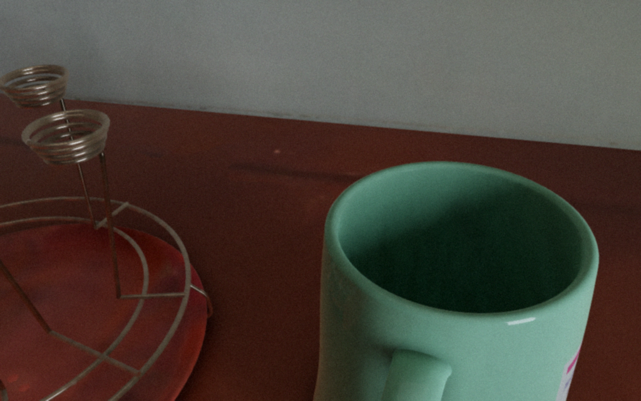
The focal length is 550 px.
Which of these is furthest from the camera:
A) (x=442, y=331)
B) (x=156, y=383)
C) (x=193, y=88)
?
(x=193, y=88)

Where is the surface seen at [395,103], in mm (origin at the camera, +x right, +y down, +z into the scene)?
(61, -78, 443)

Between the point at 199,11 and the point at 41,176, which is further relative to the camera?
the point at 199,11

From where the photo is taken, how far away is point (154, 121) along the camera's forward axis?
18.81 inches

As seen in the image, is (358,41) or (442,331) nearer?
(442,331)

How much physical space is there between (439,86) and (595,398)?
26.0 centimetres

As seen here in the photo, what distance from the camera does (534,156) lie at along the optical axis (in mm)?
407

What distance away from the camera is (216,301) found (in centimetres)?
28.9

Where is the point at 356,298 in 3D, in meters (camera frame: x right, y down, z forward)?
(0.010, 0.028, 0.156)

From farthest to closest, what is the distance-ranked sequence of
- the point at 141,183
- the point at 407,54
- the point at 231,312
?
the point at 407,54 → the point at 141,183 → the point at 231,312

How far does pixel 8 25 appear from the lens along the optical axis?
0.506 m

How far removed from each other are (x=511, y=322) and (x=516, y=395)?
0.029 m

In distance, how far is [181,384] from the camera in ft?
0.757

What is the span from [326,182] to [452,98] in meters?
0.127

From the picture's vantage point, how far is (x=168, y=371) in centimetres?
24.6

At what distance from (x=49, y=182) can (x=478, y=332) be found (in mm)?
351

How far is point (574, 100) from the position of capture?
0.403 metres

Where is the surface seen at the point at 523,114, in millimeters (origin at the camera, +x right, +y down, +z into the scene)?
(156, -66, 419)

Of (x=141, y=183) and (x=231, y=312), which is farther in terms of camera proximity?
(x=141, y=183)

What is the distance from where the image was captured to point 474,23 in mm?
393

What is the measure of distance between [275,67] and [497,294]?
11.52 inches

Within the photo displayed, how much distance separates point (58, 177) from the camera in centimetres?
40.2

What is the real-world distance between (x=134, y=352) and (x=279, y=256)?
0.315 ft
